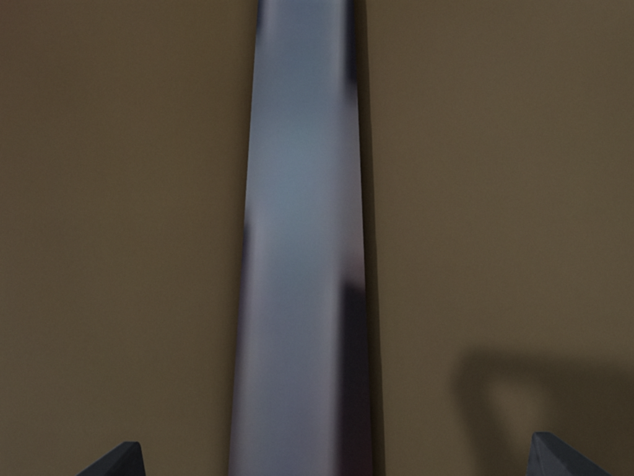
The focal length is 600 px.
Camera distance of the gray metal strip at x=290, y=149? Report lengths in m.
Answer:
0.229 m.
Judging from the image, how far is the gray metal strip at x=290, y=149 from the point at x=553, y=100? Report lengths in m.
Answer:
0.106 m.
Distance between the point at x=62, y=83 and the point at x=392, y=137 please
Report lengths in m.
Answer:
0.138 m.
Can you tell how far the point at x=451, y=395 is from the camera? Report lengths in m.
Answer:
0.211 m.
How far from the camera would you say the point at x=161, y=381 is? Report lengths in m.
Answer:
0.216 m.
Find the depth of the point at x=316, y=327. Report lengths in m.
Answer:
0.212 m.
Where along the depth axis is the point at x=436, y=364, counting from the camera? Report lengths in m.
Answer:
0.214 m.
